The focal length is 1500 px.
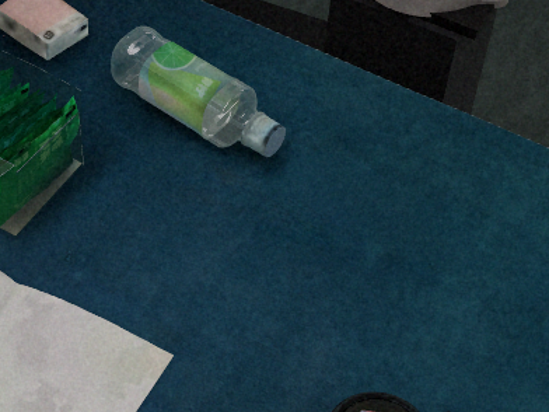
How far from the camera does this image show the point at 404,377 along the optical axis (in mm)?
1235

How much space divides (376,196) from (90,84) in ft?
0.97

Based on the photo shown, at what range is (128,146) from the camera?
4.536ft

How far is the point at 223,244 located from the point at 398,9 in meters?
0.36

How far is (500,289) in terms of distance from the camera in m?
1.30

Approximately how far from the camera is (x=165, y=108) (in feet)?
4.57

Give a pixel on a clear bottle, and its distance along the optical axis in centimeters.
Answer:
[154,56], 138.5 centimeters

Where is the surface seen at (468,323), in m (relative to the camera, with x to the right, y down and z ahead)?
(0.164, 0.099, 1.278)

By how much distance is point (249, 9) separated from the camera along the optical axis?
236.5 centimetres

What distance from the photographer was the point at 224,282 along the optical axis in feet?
4.22

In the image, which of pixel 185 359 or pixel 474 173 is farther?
pixel 474 173

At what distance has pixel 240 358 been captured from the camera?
123.4cm

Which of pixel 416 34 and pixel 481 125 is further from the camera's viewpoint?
pixel 416 34

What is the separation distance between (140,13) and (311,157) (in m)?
0.25

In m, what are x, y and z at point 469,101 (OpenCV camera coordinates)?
(0.223, -0.119, 1.730)

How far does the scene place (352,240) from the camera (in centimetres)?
132.9

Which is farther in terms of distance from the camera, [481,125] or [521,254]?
[481,125]

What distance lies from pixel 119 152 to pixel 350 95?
235mm
